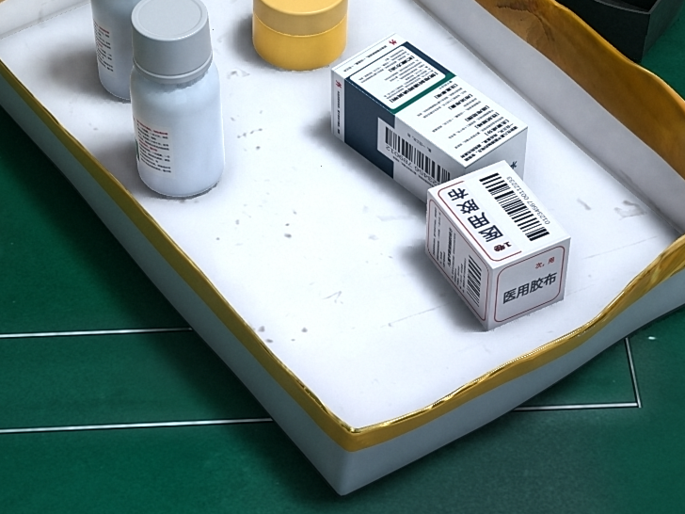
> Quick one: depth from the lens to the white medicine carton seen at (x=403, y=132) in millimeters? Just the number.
784
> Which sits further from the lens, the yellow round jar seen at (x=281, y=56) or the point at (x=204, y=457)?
yellow round jar seen at (x=281, y=56)
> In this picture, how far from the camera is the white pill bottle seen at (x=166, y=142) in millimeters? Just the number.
778
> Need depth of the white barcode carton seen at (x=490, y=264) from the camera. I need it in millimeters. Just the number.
729
